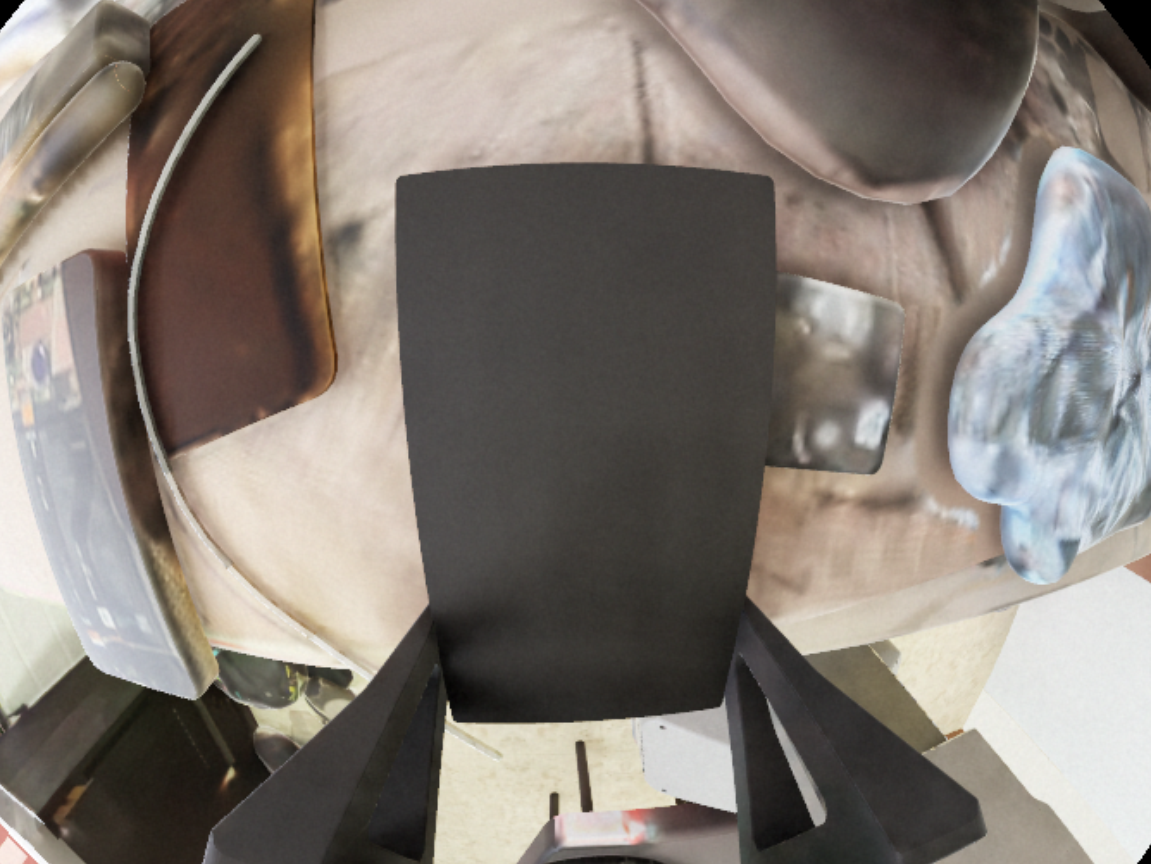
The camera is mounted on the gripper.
How far is the light blue cloth at pixel (1029, 385) to the cable at pixel (245, 583)?
[a] 9.5 in [b] 16.8 in
=> [a] 9.5 in
I'd like to know which is nearer the camera: the light blue cloth or the cable.
[a] the light blue cloth [b] the cable
=> [a] the light blue cloth
What's the minimum gripper opening that fits around the black rectangular slab?
[a] 5.8 in [b] 2.8 in [c] 1.3 in
=> [b] 2.8 in
In this picture, how far from the camera is the black rectangular slab?
[a] 3.7 in [b] 1.9 in [c] 2.6 in
=> [a] 3.7 in
